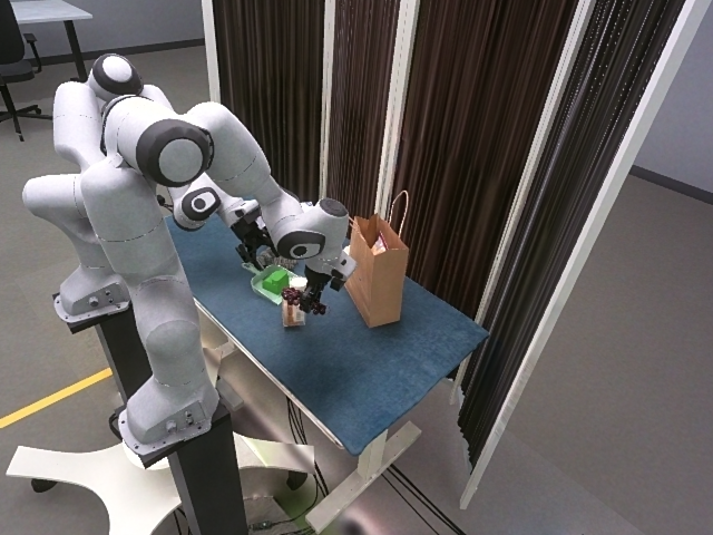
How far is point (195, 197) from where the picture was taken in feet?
4.358

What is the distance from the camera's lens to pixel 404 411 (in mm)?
1182

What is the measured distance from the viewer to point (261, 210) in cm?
110.4

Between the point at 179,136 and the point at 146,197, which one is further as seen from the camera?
the point at 146,197

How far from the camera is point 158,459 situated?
3.373 ft

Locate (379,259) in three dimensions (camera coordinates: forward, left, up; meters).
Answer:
(1.263, -0.062, 0.023)

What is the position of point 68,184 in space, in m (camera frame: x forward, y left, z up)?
(1.154, 0.710, 0.205)

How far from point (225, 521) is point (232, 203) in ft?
3.128

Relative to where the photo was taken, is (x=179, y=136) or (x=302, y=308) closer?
(x=179, y=136)

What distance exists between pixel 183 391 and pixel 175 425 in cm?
7.8

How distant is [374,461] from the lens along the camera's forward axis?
5.570ft

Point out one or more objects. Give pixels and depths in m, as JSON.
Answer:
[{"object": "brown paper bag", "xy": [380, 276], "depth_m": 1.306}, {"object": "green block", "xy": [272, 281], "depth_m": 1.457}]

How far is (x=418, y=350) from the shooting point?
4.413 feet

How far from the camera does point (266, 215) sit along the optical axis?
108.6 cm

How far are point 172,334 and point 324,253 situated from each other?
408 millimetres

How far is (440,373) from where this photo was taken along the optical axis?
4.212 feet

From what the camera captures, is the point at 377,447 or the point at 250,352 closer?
the point at 250,352

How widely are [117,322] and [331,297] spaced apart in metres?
0.643
